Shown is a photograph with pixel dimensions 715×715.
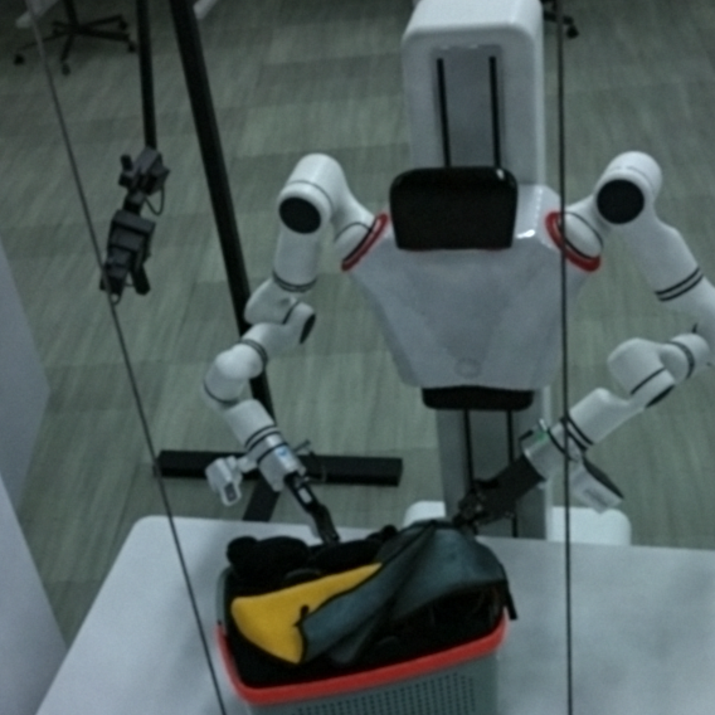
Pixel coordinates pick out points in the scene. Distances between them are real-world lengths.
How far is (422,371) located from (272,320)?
0.885 ft

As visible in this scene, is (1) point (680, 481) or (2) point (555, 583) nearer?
(2) point (555, 583)

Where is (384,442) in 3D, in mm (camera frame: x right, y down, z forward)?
(76, 240, 3455)

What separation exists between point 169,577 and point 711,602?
865 millimetres

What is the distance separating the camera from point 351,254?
1.864 m

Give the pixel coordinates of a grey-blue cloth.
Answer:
(418,592)

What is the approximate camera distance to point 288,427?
3.567 meters

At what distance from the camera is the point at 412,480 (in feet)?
10.838

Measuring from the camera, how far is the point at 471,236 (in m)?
1.716

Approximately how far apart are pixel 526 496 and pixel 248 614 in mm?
803

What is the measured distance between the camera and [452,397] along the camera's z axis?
6.533ft

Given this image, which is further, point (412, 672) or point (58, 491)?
point (58, 491)

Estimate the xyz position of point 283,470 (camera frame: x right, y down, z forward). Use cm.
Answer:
(-10.9, 16.6, 180.8)

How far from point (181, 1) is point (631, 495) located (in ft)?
5.291

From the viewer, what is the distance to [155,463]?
1222mm

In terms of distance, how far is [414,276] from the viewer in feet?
5.981

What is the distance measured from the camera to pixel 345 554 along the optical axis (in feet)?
5.582
